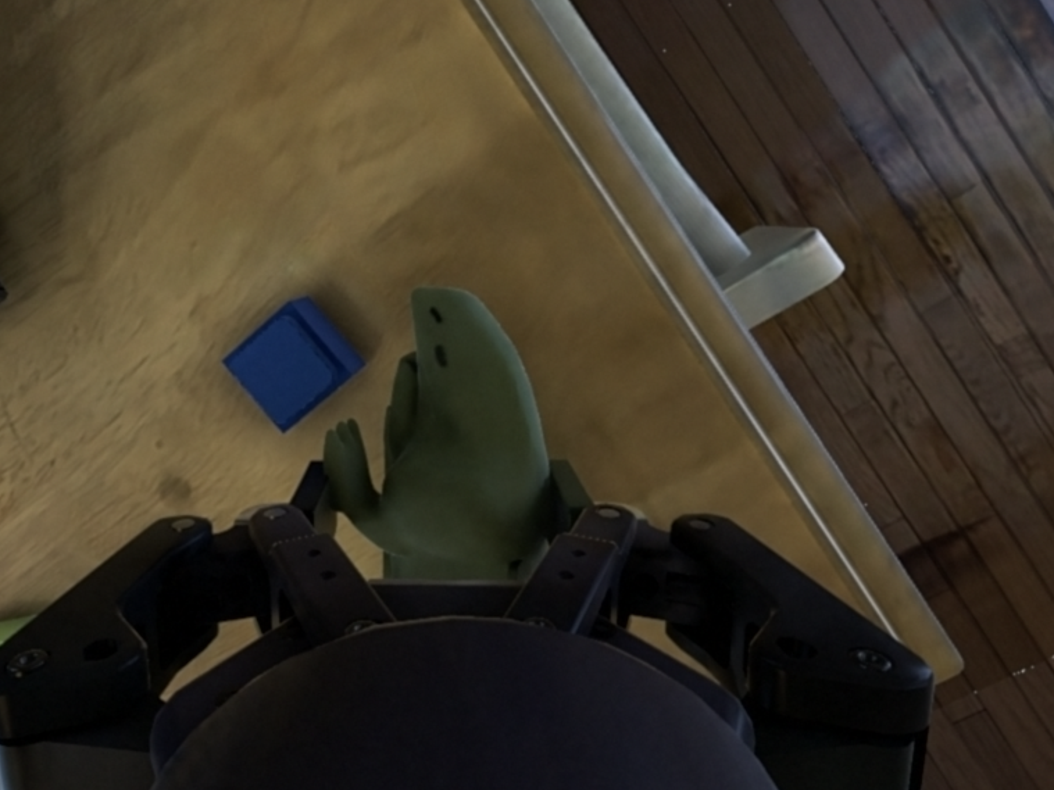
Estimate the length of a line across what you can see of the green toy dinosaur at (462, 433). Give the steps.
True span ≈ 5.7 cm
Edges: (327, 430), (542, 436)
Apparent span = √((542 - 327)² + (436 - 430)²) = 215 px
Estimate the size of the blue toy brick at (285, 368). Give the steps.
True span ≈ 3.6 cm
Edges: (252, 396), (334, 327)
Apparent span = √((334 - 252)² + (396 - 327)²) = 107 px
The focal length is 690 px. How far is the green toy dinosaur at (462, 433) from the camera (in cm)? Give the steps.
Distance from the camera = focal length · true span / apparent span = 690 · 5.7 / 215 = 18.3 cm
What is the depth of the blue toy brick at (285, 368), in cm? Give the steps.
Distance from the camera = focal length · true span / apparent span = 690 · 3.6 / 107 = 23.2 cm
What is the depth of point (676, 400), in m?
0.227
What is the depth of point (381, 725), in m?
0.056
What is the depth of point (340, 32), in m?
0.225
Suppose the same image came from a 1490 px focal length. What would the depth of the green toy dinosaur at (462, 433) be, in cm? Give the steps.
Distance from the camera = focal length · true span / apparent span = 1490 · 5.7 / 215 = 39.5 cm
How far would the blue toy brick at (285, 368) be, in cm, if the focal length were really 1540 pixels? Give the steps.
Distance from the camera = focal length · true span / apparent span = 1540 · 3.6 / 107 = 51.8 cm
